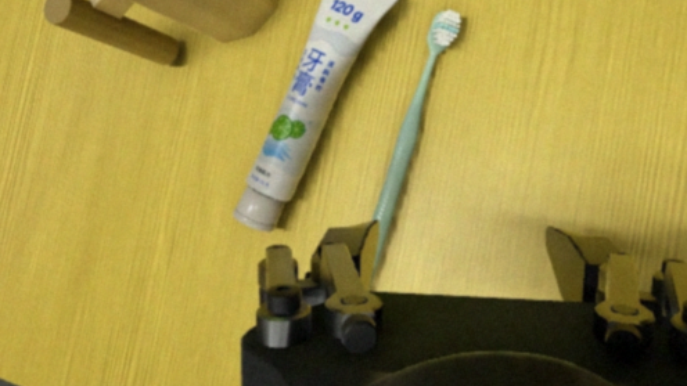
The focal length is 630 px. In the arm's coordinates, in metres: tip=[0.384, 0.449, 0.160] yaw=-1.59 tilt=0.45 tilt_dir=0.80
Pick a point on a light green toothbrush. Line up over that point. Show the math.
Light green toothbrush: pixel (439, 35)
Where the gripper would land: (532, 235)
Offset right in the image: about -0.054 m
Offset up in the image: about 0.118 m
Image right, in the arm's axes = (cos(yaw), sin(yaw)) = (cos(-1.59), sin(-1.59)) = (-0.019, -1.000)
Image up, in the arm's axes = (-sin(yaw), cos(yaw)) = (1.000, -0.019)
Move = offset right * image right + offset up * image up = -0.054 * (-0.019, -1.000) + 0.118 * (1.000, -0.019) = (0.119, 0.052) m
Goal = tip + move = (0.384, 0.449) + (0.119, 0.052) = (0.503, 0.501) m
Length of the move = sqrt(0.119^2 + 0.052^2) = 0.130 m
Already lined up (within 0.02 m)? 0.130 >= 0.02, so no
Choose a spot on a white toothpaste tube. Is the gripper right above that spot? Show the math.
White toothpaste tube: pixel (335, 31)
Where the gripper would land: (532, 235)
Offset right in the image: about -0.117 m
Offset up in the image: about 0.122 m
Image right, in the arm's axes = (cos(yaw), sin(yaw)) = (cos(-1.59), sin(-1.59)) = (-0.019, -1.000)
Image up, in the arm's axes = (-sin(yaw), cos(yaw)) = (1.000, -0.019)
Move = offset right * image right + offset up * image up = -0.117 * (-0.019, -1.000) + 0.122 * (1.000, -0.019) = (0.124, 0.115) m
Goal = tip + move = (0.384, 0.449) + (0.124, 0.115) = (0.508, 0.564) m
Length of the move = sqrt(0.124^2 + 0.115^2) = 0.169 m
Lined up (within 0.02 m)? 0.169 >= 0.02, so no
